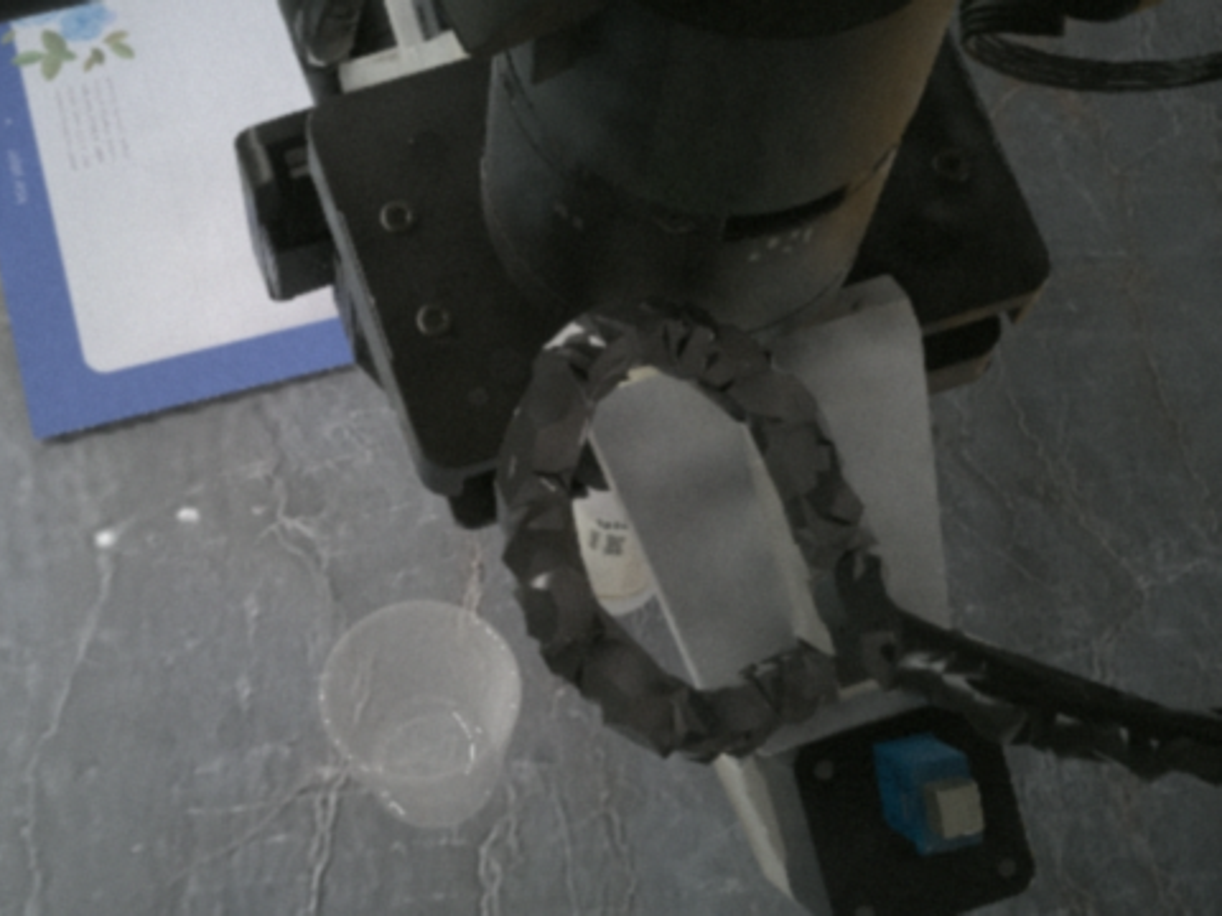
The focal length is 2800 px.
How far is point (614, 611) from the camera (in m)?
0.602
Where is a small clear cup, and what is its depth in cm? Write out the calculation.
Location: (406, 695)
Opposite edges: (383, 805), (450, 604)
Apparent size = sqrt((450 - 383)**2 + (805 - 604)**2) = 212 px
Real size ~ 4.9 cm
Distance = focal length * real size / apparent size = 2800 * 4.9 / 212 = 64.7 cm
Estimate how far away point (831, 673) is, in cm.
37.6
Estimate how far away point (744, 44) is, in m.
0.325
